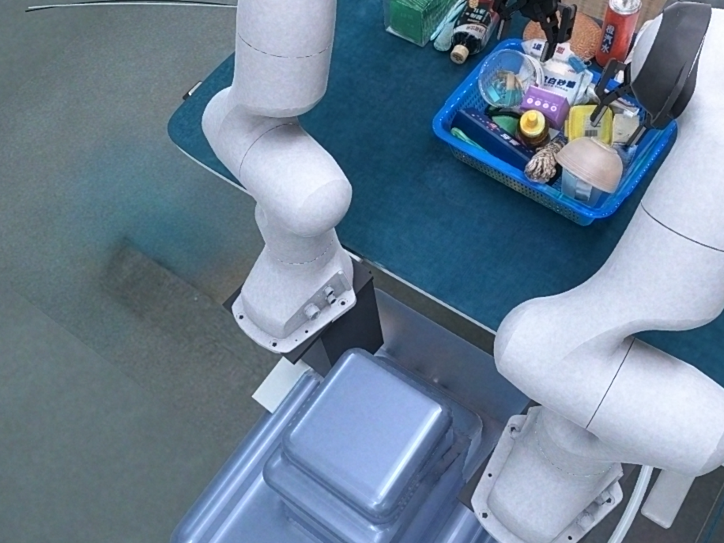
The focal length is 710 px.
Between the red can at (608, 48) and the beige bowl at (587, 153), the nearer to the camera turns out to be the beige bowl.
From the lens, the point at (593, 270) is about 1196 mm away.
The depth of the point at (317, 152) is 891 mm.
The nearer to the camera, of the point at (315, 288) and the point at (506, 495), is the point at (506, 495).
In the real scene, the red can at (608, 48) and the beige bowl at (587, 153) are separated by 326 mm, point to point.
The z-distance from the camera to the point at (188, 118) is 1445 mm.
